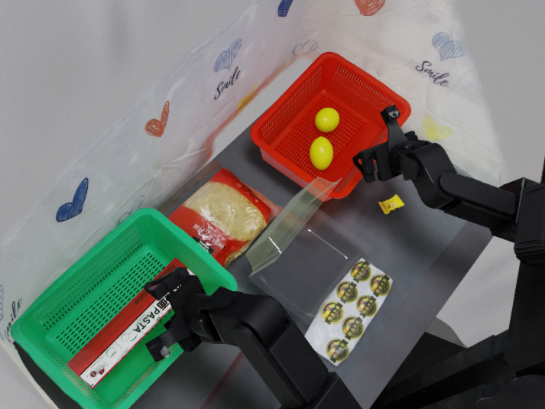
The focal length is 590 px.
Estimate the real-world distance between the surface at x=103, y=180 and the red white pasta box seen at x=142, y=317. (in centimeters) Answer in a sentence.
The distance separating the surface at x=103, y=180 and the red white pasta box seen at x=142, y=317 is roughly 29 cm.

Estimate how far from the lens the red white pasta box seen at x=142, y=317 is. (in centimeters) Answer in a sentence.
The distance from the camera to the red white pasta box seen at x=142, y=317 is 112 cm.

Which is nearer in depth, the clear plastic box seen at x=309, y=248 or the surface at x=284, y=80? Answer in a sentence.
The clear plastic box seen at x=309, y=248 and the surface at x=284, y=80 differ in depth, and the closer of them is the clear plastic box seen at x=309, y=248.

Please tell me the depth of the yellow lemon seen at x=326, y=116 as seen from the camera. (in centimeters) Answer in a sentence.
The estimated depth of the yellow lemon seen at x=326, y=116 from the camera is 140 cm.

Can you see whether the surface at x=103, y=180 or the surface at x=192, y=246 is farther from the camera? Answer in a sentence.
Comparing how far the surface at x=103, y=180 and the surface at x=192, y=246 are from the camera, the farther is the surface at x=192, y=246.

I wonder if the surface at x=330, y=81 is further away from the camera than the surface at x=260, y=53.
yep

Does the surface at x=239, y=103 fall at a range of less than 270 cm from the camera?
yep

